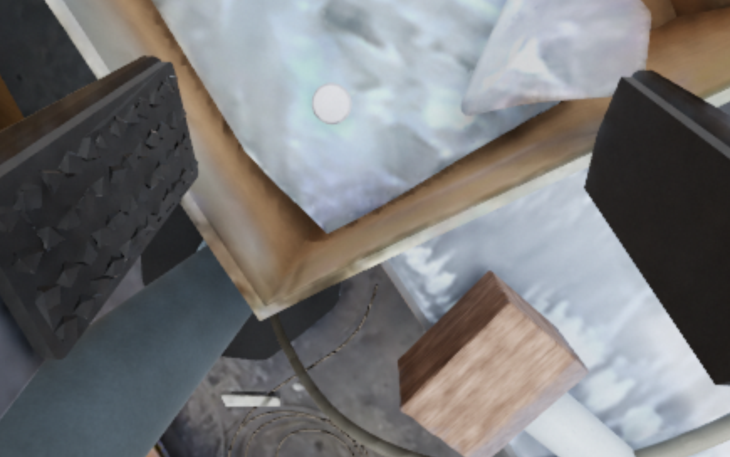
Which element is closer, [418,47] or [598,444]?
[418,47]

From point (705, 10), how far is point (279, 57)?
21.1cm

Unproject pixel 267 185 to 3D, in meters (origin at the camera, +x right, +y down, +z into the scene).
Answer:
(-0.046, -0.020, 0.210)

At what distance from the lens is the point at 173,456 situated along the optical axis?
1.281 metres

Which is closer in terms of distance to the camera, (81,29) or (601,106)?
(81,29)

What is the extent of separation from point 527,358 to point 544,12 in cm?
17.5

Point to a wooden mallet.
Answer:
(512,348)

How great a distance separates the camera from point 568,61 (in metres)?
0.137

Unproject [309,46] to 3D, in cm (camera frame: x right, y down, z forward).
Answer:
(-2.3, -7.5, 18.2)

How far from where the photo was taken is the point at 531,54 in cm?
14.6

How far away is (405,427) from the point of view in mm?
1202

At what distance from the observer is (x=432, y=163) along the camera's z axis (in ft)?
0.645

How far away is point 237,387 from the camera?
1210mm

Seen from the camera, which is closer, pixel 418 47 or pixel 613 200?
pixel 613 200

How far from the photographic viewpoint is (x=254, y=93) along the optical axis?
0.616 feet

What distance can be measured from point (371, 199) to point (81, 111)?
0.139 metres

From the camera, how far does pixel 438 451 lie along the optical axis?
1.213m

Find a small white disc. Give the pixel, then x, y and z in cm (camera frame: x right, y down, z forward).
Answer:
(336, 99), at (-1.2, -5.3, 18.1)

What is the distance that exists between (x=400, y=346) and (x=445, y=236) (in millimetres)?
913
